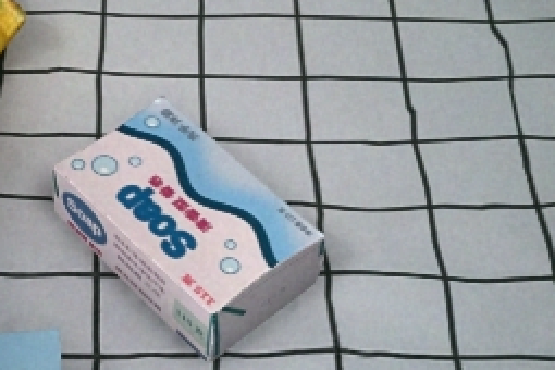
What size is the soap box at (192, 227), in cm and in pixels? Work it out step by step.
Physical size ≈ 10.1 cm
Endpoints: (102, 137), (276, 311)
Size in pixels = √((276 - 102)² + (311 - 137)²) = 246 px
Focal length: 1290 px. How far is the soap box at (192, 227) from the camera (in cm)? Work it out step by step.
Depth = focal length · physical size / size in pixels = 1290 · 10.1 / 246 = 53.0 cm
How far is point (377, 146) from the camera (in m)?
0.579
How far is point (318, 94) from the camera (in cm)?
59.8
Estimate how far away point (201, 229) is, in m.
0.508
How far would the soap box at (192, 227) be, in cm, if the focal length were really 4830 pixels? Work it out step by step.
Depth = focal length · physical size / size in pixels = 4830 · 10.1 / 246 = 198.3 cm
